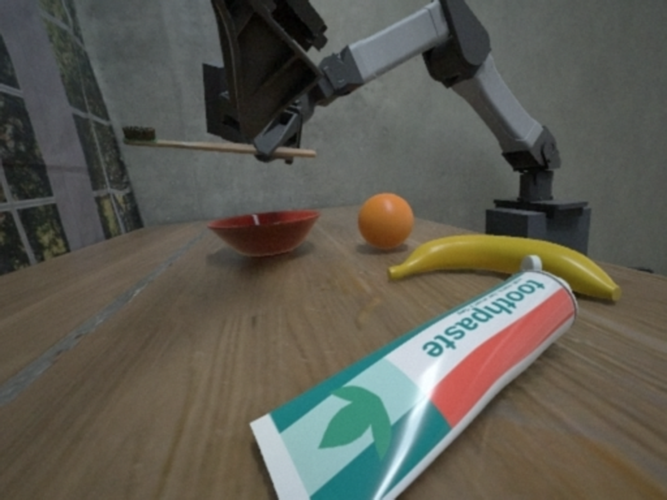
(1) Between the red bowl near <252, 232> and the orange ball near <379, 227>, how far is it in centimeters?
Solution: Approx. 16.2 cm
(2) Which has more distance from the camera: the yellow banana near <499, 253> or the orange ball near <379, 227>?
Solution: The orange ball
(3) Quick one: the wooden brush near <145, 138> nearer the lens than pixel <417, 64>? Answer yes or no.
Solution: Yes
